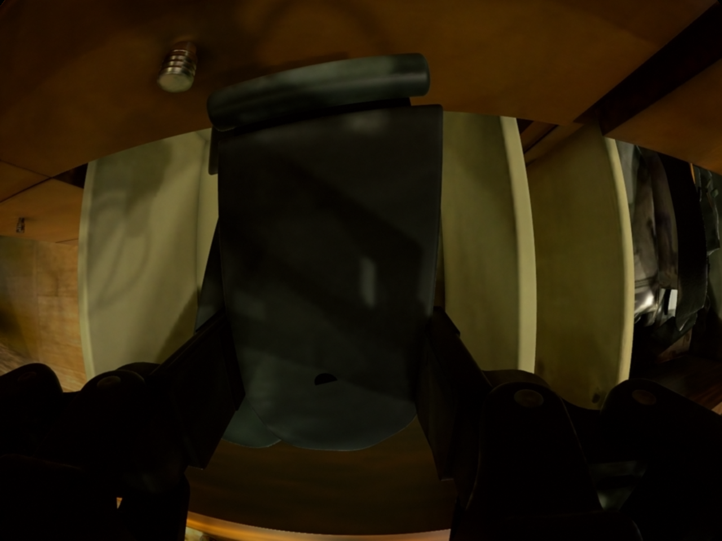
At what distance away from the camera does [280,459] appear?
0.703 feet

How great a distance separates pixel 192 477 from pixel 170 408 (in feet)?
0.681

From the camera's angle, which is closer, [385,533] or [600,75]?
[600,75]

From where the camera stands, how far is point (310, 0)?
65mm

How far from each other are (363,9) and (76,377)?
1.986 meters

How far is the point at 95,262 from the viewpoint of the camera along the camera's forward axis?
0.171 metres

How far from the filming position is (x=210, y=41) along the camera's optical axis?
0.248 feet

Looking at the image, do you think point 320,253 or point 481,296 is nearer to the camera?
point 320,253

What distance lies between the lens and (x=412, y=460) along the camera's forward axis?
21.3cm

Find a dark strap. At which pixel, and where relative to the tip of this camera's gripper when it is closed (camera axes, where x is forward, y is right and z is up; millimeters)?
(687,194), offset (56, 263, 79)

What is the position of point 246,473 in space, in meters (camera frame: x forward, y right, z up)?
(0.188, -0.087, -0.155)

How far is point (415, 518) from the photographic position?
0.467 feet

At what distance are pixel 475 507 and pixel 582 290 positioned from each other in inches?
9.34

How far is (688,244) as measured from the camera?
137mm

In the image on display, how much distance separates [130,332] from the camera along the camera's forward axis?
0.208 meters

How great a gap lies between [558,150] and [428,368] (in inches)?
9.83

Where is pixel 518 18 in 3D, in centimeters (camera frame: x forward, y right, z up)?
(6.7, 5.1, 8.1)

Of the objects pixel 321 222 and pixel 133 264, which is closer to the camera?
pixel 321 222
